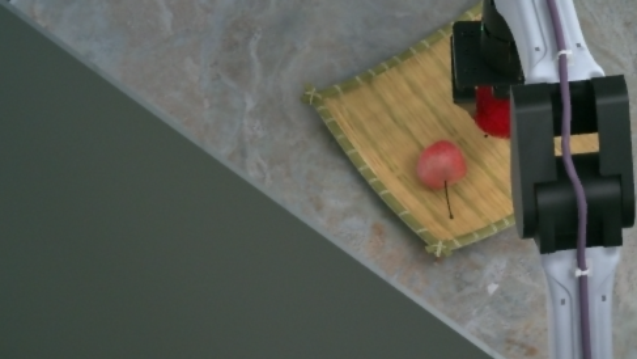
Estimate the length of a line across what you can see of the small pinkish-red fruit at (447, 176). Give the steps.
Physical span ~ 3.6 cm
Edges: (433, 188), (465, 163)
Apparent span = sqrt((465 - 433)**2 + (188 - 163)**2) = 41 px
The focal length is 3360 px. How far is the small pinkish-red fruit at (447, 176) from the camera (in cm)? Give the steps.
Depth = focal length * physical span / apparent span = 3360 * 3.6 / 41 = 295.0 cm
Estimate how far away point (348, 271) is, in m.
1.930
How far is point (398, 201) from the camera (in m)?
3.025
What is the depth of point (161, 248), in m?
2.092
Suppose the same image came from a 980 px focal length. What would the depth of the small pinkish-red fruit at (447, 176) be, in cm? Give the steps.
Depth = focal length * physical span / apparent span = 980 * 3.6 / 41 = 86.0 cm
